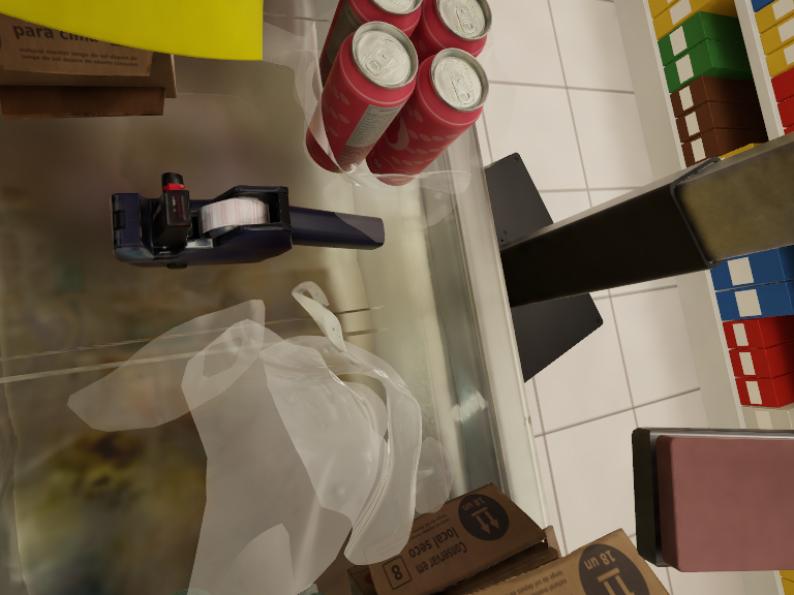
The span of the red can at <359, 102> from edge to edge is 2.5 in.
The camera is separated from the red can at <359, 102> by 13.8 in.
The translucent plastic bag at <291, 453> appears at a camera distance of 14.4 in.
